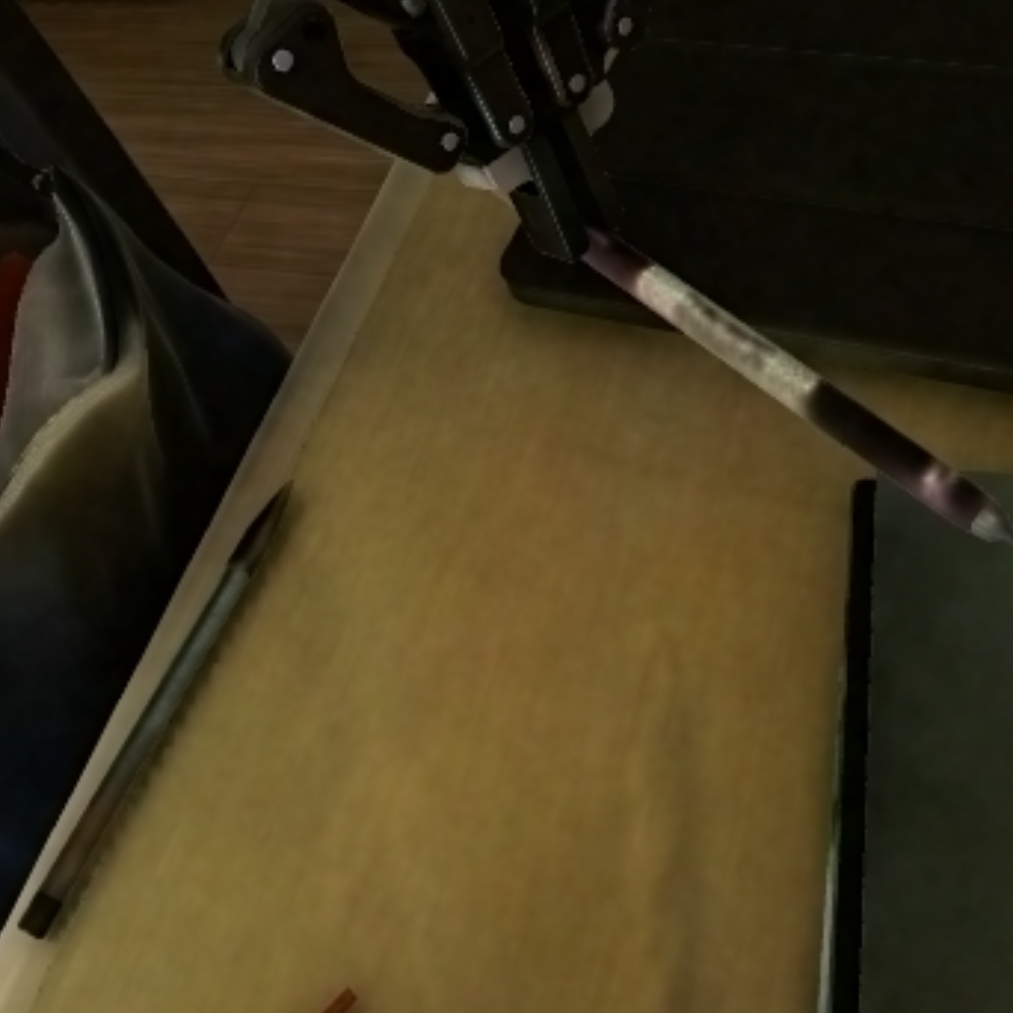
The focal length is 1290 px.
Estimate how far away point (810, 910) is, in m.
0.30
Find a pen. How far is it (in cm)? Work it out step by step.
Location: (69, 857)
Opposite edges: (28, 935), (292, 480)
Size in the image = sqrt((292 - 28)^2 + (935 - 480)^2) = 526 px
Physical size ≈ 14.7 cm
Depth = focal length * physical size / size in the image = 1290 * 14.7 / 526 = 36.1 cm
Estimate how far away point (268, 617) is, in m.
0.39
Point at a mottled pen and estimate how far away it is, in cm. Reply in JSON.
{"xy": [845, 425], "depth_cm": 29.4}
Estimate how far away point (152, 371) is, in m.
0.42
